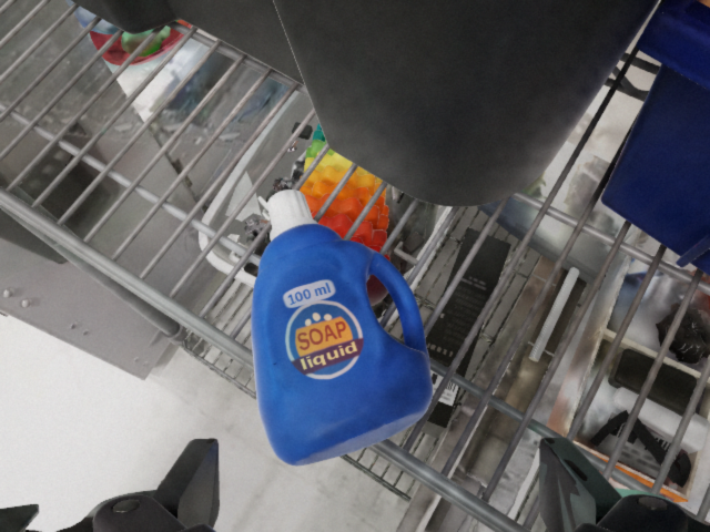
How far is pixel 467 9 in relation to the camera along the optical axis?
0.164 meters

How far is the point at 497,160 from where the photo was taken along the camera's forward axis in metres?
0.250

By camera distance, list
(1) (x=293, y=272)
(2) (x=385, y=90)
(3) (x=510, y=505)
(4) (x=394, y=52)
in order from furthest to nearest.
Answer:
(3) (x=510, y=505) > (1) (x=293, y=272) > (2) (x=385, y=90) > (4) (x=394, y=52)

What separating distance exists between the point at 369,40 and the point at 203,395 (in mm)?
906

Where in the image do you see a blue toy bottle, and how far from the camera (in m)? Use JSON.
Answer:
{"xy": [300, 338], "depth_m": 0.236}

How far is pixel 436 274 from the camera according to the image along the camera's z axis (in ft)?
3.526

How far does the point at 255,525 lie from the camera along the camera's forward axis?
36.69 inches

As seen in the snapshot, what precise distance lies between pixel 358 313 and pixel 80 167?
0.482 metres

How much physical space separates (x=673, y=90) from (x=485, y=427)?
2.132ft

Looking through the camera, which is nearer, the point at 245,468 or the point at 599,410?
the point at 599,410

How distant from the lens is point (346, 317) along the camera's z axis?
9.52 inches

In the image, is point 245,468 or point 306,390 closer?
point 306,390

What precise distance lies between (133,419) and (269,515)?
286mm

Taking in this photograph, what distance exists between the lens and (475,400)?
0.812m

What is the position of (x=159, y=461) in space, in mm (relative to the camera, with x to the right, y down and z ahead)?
(-326, 326, 977)

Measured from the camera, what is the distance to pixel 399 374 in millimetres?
231

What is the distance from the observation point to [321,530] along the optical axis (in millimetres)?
924

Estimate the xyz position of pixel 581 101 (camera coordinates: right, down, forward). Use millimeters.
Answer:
(87, -64, 226)
